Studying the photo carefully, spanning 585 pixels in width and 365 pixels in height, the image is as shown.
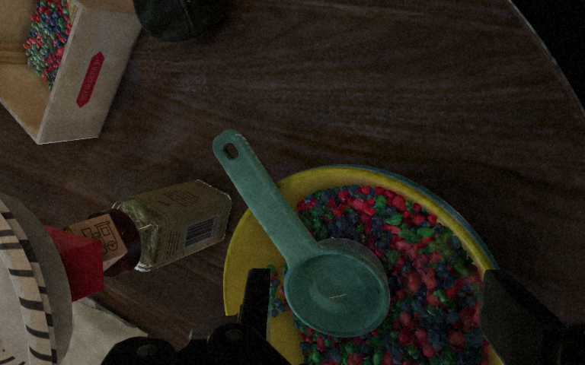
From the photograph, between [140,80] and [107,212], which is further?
[140,80]

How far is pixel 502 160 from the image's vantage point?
29.5 cm

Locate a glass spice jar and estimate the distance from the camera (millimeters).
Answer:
(190,227), 372 millimeters

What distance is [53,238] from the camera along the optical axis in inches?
11.27

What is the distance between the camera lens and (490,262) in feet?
0.79

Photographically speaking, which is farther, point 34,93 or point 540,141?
point 34,93

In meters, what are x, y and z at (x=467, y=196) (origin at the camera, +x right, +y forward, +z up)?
(0.106, 0.309, -0.009)

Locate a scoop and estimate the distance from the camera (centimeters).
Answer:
(321, 273), 32.9 centimeters

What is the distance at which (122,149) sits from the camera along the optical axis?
18.39 inches

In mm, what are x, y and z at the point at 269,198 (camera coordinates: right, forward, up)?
(-13, 286, -9)

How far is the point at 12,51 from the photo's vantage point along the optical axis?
19.47 inches

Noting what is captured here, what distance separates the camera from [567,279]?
288mm

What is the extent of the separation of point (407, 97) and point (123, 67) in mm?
256

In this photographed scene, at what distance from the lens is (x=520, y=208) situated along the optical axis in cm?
29.4

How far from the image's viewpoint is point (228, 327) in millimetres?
117

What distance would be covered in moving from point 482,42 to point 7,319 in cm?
31.1

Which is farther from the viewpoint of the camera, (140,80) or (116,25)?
(140,80)

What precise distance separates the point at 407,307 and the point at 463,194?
0.08 meters

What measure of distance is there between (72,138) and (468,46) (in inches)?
13.45
